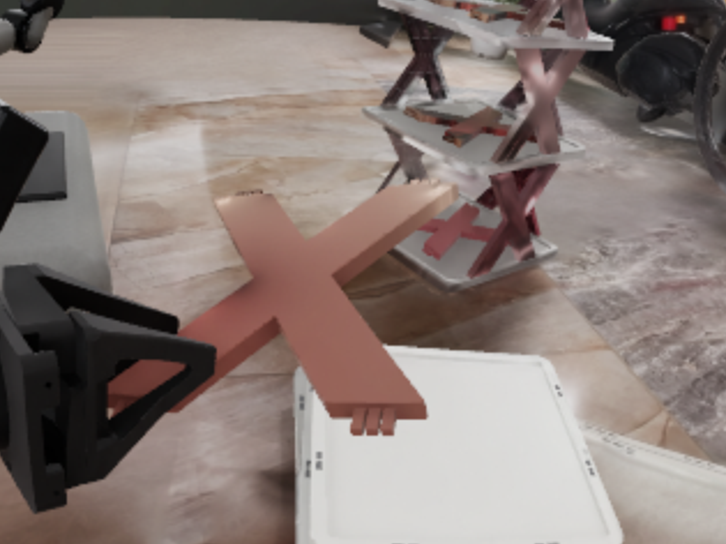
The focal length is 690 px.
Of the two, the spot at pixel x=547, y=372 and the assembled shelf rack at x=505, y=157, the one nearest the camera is the spot at pixel x=547, y=372.
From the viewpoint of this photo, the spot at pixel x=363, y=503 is 55.2 centimeters away.
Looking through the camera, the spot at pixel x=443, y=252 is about 106.5 centimeters away.
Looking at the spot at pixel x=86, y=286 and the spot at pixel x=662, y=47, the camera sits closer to the spot at pixel x=86, y=286.
